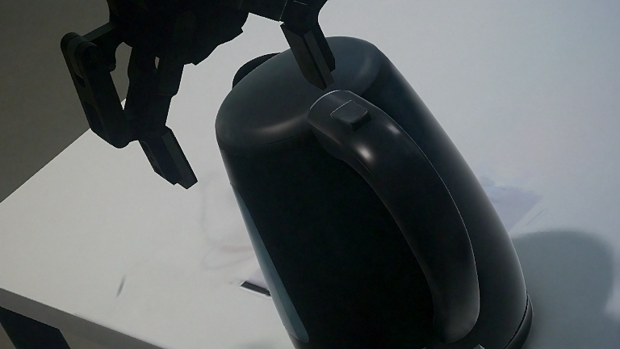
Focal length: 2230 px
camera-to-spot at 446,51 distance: 1.80 metres
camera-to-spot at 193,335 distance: 1.61 metres
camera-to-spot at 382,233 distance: 1.36 metres
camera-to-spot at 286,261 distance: 1.38 metres
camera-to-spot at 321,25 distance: 1.92 metres
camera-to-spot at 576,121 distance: 1.63 metres
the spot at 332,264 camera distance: 1.36 metres
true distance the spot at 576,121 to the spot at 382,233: 0.32 metres
